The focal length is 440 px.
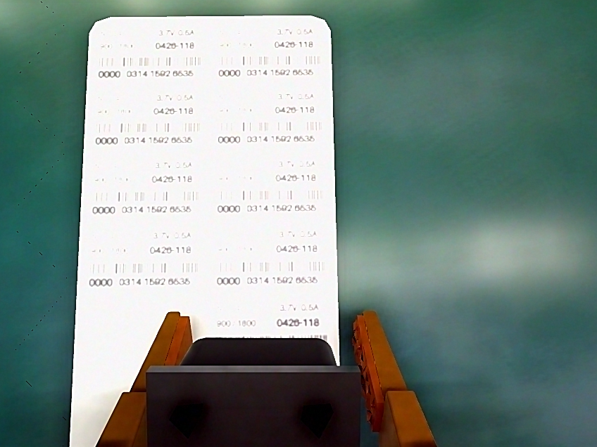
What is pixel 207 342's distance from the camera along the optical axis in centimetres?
6.9

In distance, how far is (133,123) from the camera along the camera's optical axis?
0.166 metres

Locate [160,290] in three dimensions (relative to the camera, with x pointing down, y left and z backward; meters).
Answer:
(0.025, 0.051, -0.159)

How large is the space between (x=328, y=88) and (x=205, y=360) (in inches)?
5.25

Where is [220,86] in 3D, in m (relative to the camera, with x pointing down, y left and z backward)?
(-0.054, 0.030, -0.169)

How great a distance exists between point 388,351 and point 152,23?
5.94 inches

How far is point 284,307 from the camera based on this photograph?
0.159m

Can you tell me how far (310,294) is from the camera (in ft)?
0.527

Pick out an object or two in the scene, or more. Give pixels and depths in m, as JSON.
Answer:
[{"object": "white label sheet", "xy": [114, 334], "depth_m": 0.156}]

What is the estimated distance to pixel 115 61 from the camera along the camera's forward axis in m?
0.169

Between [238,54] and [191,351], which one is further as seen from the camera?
[238,54]

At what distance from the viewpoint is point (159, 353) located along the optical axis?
0.125m

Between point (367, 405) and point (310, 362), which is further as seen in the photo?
point (367, 405)

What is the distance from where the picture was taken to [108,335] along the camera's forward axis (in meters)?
0.156

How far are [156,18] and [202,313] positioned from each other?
11.8cm

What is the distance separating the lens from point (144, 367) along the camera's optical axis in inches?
4.75

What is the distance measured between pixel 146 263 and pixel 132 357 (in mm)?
34

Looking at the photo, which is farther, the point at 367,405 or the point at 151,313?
the point at 151,313
